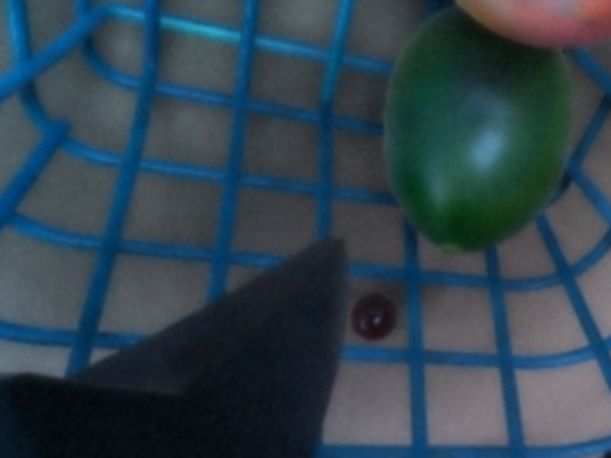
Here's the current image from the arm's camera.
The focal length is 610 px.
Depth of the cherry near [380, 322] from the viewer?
27.4 cm
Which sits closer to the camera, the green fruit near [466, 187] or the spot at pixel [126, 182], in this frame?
the green fruit near [466, 187]
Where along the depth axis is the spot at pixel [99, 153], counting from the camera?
19.6 cm
